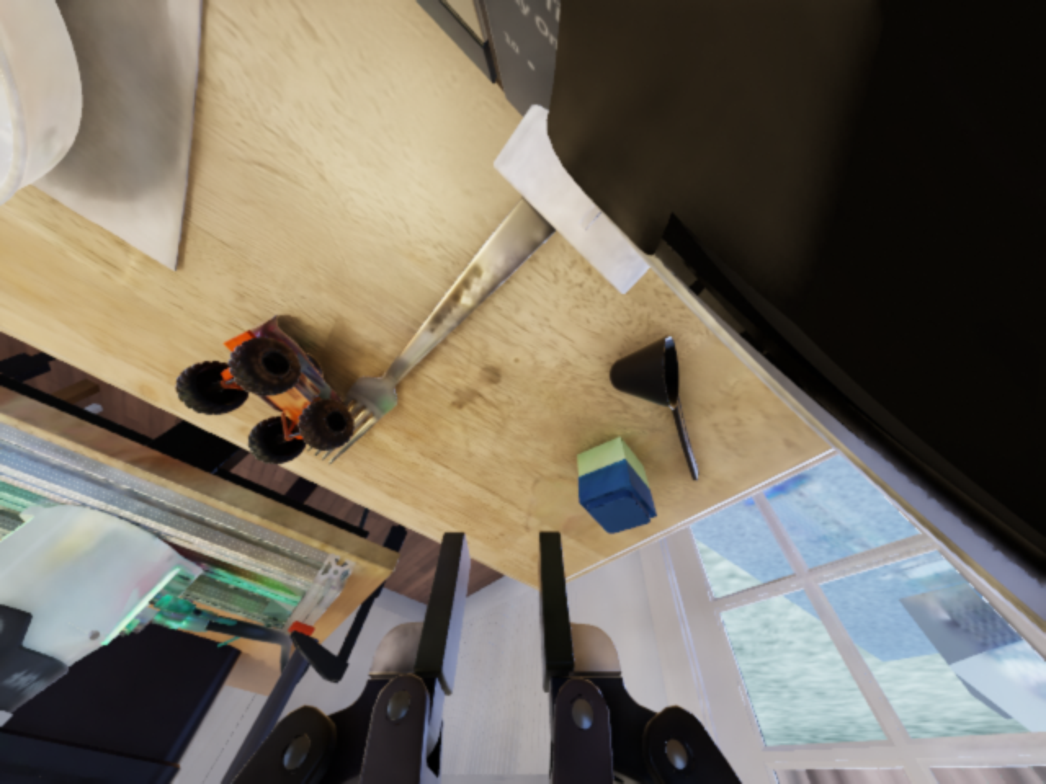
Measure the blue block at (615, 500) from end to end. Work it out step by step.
True size ≈ 3.7 cm
Edges: (603, 467), (627, 529)
Size in pixels = sqrt((627 - 603)^2 + (529 - 467)^2) = 66 px
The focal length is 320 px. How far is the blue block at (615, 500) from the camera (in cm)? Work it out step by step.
Depth = focal length * true size / size in pixels = 320 * 3.7 / 66 = 17.9 cm
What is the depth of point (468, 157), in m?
0.13
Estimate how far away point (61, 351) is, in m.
0.22
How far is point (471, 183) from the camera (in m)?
0.13
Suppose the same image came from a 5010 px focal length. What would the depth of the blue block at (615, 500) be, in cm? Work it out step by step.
Depth = focal length * true size / size in pixels = 5010 * 3.7 / 66 = 280.9 cm
